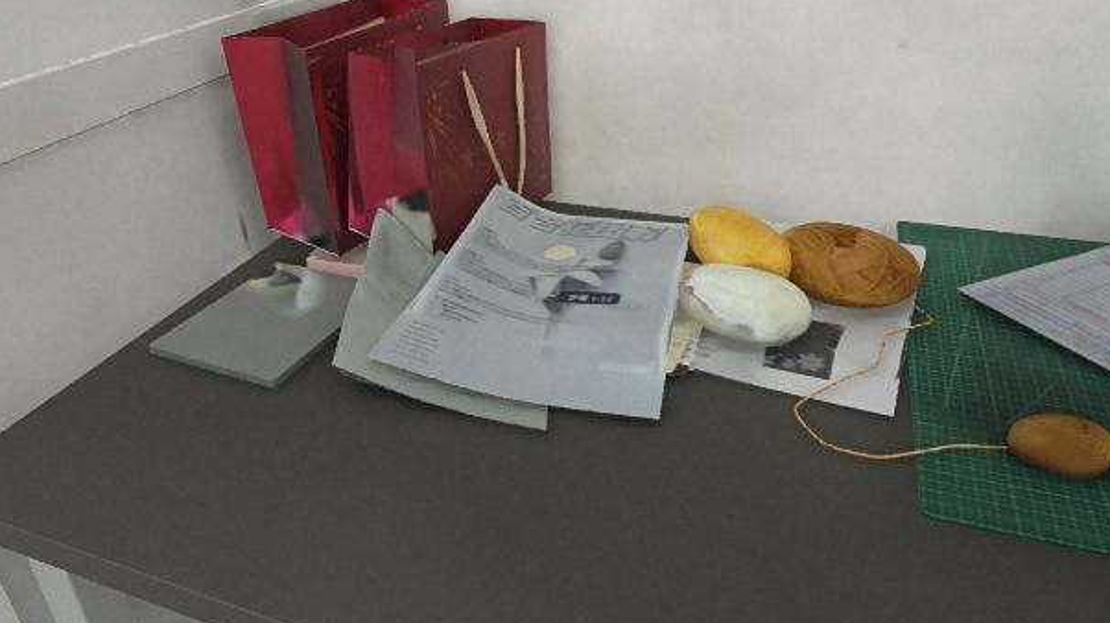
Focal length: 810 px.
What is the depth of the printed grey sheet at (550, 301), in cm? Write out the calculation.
Real size ≈ 20.9 cm
Opposite edges: (431, 277), (672, 326)
Size in the image = √((672 − 431)² + (326 − 277)²) = 246 px
Distance from the camera = focal length × real size ÷ size in the image = 810 × 20.9 ÷ 246 = 68.8 cm
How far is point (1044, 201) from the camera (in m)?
0.80
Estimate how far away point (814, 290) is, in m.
0.70
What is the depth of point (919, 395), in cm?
58.8
